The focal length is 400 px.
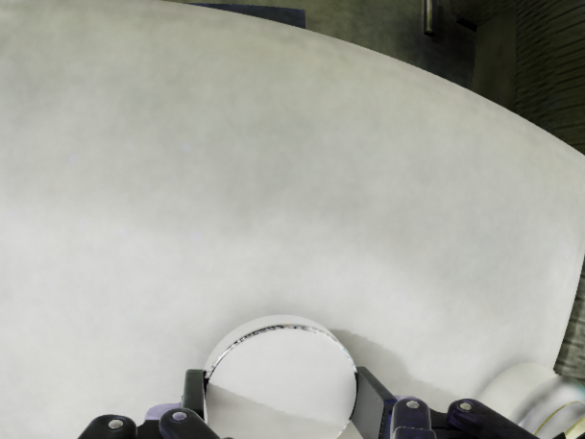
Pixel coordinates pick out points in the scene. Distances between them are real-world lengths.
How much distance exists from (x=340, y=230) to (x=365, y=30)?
0.587 m

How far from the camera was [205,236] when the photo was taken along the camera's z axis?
16.7 cm

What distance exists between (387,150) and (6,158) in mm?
175

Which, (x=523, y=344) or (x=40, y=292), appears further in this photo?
(x=523, y=344)

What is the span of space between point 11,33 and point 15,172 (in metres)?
0.071

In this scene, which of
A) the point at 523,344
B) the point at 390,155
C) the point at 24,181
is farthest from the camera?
the point at 523,344

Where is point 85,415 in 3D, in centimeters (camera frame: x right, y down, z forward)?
(-9.7, 9.3, 15.7)

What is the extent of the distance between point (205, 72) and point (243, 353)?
11.8 cm

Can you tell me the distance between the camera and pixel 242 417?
140 mm

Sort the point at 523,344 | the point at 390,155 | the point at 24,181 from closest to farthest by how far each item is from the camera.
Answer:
the point at 24,181 → the point at 390,155 → the point at 523,344

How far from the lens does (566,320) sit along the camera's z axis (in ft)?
0.700

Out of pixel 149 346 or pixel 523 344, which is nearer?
pixel 149 346

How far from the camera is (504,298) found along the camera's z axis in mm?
200

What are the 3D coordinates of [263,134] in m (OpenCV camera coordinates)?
(-0.012, -0.036, 0.171)

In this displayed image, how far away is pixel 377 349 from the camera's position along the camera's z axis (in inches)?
7.28

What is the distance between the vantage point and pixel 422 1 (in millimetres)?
672

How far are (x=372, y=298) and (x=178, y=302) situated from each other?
0.089 meters

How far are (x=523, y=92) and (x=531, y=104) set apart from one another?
24 mm

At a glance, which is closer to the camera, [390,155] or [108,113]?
[108,113]

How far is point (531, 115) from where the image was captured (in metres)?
0.380

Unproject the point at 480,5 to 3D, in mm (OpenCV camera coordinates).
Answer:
(314, -345, 544)

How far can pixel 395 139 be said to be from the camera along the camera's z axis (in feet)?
0.602

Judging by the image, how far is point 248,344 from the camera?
5.48 inches
